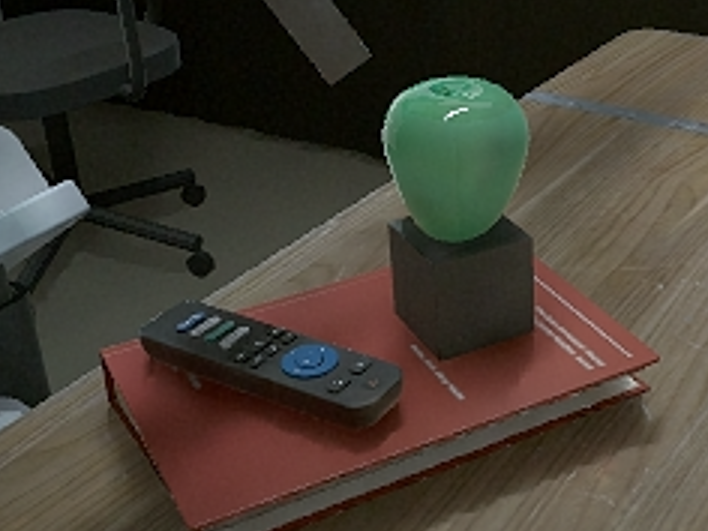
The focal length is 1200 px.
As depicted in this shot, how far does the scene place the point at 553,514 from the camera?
545mm

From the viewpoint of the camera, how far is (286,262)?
0.784 meters

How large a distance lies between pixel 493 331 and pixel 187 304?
15.6 centimetres

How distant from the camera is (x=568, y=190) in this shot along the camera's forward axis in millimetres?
842

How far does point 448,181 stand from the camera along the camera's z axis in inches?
21.76

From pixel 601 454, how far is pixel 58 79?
6.399 ft

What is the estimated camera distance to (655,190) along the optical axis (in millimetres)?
830

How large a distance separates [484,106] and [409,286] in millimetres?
105

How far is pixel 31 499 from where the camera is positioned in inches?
23.51

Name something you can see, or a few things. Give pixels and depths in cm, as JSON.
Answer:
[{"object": "tv remote", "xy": [184, 328], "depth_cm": 60.6}, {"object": "red book", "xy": [238, 499], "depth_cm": 52.1}, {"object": "small grey block", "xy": [439, 298], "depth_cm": 57.8}]

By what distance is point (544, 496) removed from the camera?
55.7 centimetres

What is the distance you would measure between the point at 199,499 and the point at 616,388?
0.224m

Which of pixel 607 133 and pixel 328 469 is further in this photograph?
pixel 607 133

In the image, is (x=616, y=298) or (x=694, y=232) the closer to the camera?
(x=616, y=298)

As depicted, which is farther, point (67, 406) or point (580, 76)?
point (580, 76)

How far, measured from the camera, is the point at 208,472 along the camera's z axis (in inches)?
21.21

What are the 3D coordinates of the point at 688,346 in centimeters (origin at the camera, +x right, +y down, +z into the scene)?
(18.5, 4.5, 65.3)

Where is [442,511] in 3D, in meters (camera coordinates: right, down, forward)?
(0.041, 0.112, 0.556)
